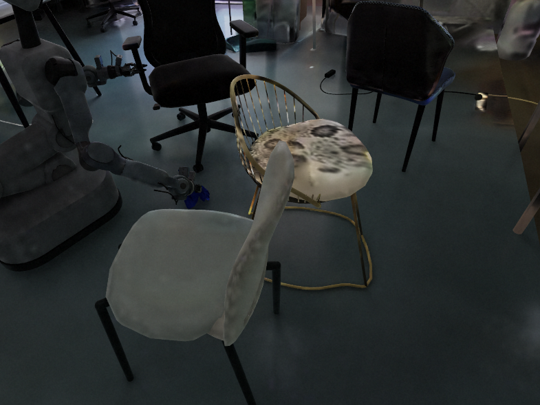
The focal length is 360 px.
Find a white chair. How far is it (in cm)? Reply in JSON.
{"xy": [188, 290], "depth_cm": 91.5}
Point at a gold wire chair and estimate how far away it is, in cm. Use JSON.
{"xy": [244, 148], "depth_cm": 108.4}
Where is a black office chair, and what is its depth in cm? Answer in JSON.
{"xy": [190, 78], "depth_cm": 183.2}
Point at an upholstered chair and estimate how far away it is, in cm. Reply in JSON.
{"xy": [415, 62], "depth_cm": 145.0}
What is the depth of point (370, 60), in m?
1.59
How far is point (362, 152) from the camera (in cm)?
127.9
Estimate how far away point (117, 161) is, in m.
1.35
